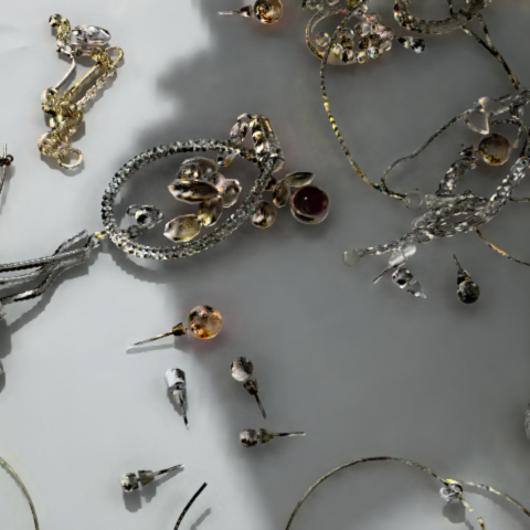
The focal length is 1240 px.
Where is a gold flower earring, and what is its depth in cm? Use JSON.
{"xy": [208, 200], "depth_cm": 33.1}
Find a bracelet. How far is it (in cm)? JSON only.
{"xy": [449, 22], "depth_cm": 35.8}
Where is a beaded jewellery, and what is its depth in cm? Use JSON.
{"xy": [374, 45], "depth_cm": 35.4}
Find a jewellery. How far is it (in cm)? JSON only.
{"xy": [477, 113], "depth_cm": 34.3}
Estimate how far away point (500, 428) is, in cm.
30.3
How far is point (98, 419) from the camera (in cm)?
30.9
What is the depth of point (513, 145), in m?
0.341
